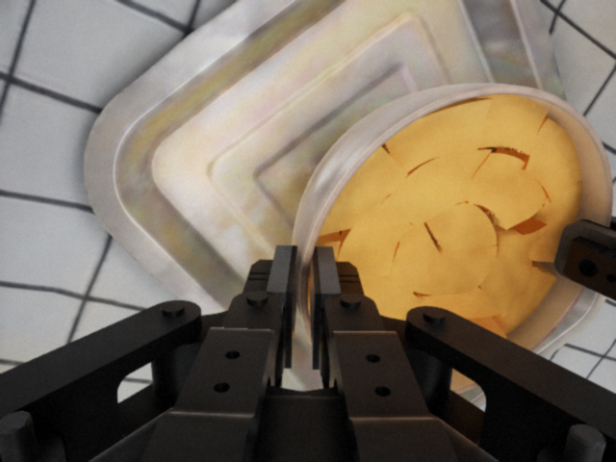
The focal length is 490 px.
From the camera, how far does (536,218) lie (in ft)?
0.597

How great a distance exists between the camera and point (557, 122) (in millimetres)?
163

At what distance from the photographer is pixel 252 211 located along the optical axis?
210 millimetres

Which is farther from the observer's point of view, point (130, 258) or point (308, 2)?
point (130, 258)

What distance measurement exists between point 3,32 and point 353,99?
0.412 feet

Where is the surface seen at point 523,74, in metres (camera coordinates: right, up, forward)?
(0.092, 0.067, 0.210)

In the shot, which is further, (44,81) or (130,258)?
(130,258)

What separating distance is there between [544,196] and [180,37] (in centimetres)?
14.1

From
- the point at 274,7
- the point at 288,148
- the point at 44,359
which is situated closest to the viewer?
the point at 44,359

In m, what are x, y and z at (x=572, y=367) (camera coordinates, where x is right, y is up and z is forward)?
(0.183, -0.094, 0.339)

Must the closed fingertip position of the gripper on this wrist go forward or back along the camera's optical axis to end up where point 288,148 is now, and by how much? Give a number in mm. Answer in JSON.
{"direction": "forward", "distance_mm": 50}

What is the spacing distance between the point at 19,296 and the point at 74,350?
125mm

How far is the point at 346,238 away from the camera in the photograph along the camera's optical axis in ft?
0.531

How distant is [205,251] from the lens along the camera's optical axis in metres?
0.208

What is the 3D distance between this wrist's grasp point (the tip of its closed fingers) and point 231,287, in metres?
0.071

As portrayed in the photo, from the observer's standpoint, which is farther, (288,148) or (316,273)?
(288,148)

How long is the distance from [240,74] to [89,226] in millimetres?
84

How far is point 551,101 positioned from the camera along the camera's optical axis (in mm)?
146

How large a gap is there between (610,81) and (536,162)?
120 mm

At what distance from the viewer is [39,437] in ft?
0.269

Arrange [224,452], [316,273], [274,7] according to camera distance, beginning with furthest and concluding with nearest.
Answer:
[274,7], [316,273], [224,452]

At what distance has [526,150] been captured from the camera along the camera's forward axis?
15.8 centimetres

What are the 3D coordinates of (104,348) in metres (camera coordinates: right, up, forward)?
(-0.039, -0.023, 0.094)

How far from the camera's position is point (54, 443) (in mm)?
81

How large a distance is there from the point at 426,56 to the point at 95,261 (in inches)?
6.33

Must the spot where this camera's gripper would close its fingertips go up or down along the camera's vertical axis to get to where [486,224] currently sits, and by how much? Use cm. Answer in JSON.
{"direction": "up", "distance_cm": 1.8}

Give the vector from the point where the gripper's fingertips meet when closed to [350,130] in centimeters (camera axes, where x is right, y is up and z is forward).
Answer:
(1.5, 4.9, 0.4)
